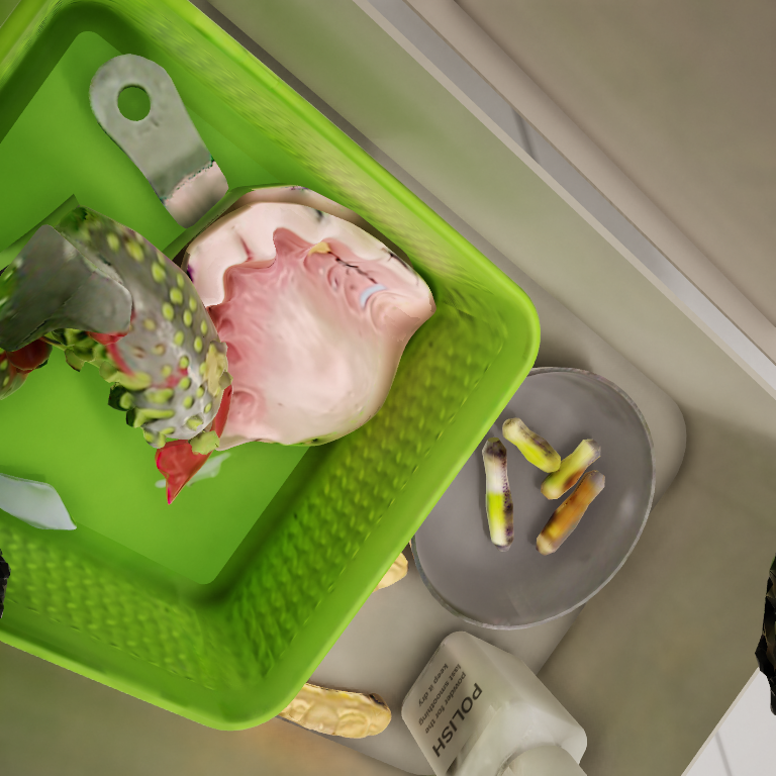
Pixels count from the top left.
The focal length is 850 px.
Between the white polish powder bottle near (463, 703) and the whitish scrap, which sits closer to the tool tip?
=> the whitish scrap
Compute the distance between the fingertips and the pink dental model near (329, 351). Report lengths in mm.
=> 135 mm
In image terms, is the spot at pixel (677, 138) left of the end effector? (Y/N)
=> N
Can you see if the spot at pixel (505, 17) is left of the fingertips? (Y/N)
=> N
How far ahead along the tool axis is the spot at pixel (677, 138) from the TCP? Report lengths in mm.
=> 99 mm
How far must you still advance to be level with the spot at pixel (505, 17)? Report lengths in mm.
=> 113 mm
